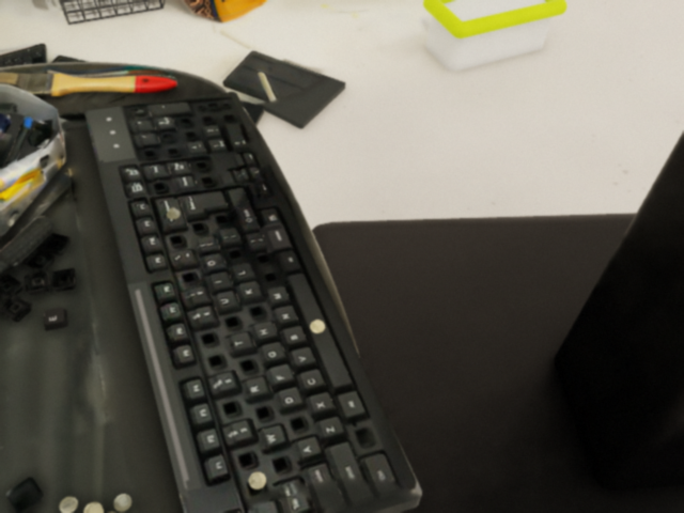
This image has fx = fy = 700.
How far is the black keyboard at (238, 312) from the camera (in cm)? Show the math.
Real size ≈ 14.2 cm
Edges: (140, 337), (328, 290)
Size in the image = √((328 - 140)² + (337 - 290)²) = 194 px
Distance from the camera = focal length · real size / size in the image = 700 · 14.2 / 194 = 51.2 cm
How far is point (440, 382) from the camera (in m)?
0.70
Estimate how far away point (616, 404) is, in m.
0.60
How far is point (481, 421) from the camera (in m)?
0.68
